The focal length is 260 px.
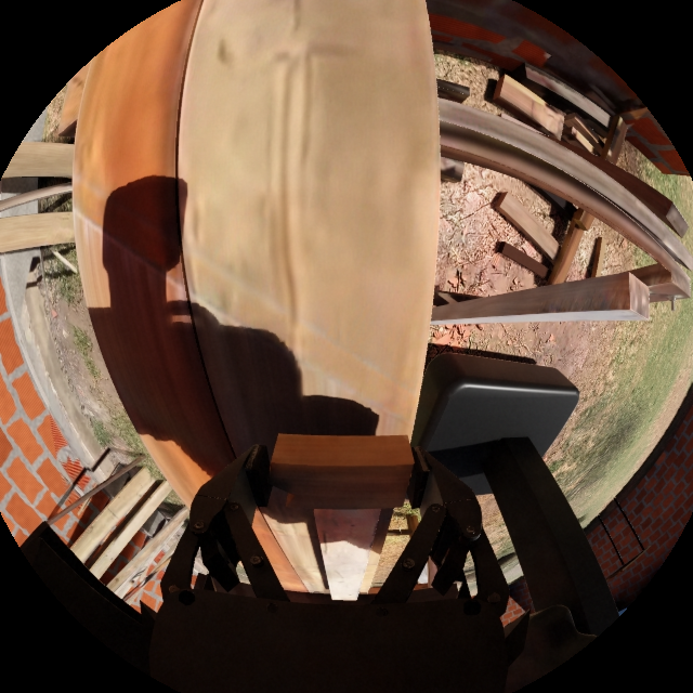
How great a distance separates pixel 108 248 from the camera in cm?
10.3

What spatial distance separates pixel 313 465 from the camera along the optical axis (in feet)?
0.352

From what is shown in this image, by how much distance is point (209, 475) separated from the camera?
0.184m

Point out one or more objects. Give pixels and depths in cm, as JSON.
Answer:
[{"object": "brown sawhorse", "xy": [582, 167], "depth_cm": 9.2}, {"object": "leaning pale plank", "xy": [104, 519], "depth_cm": 88.3}, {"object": "small wooden block", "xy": [316, 475], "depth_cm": 11.0}, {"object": "orange brown bench plank", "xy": [113, 158], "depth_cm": 7.9}]

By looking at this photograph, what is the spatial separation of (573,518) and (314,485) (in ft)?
2.694

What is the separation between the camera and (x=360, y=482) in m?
0.112

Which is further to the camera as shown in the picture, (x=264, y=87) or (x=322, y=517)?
(x=322, y=517)

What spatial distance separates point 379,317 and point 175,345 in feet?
0.375

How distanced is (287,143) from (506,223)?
0.857 m

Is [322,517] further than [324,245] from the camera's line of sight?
Yes

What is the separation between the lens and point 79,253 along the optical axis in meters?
0.101

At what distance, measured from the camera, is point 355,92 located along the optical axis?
0.076 m

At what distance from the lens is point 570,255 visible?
0.644 metres

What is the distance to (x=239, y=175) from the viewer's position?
9.3cm

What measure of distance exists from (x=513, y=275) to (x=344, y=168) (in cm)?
89.1

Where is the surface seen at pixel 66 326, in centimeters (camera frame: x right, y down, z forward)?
(-144.5, -10.3, 81.1)

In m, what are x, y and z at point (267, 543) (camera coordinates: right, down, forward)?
(-0.093, 0.233, 0.244)

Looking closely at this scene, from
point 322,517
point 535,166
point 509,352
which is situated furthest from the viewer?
point 509,352
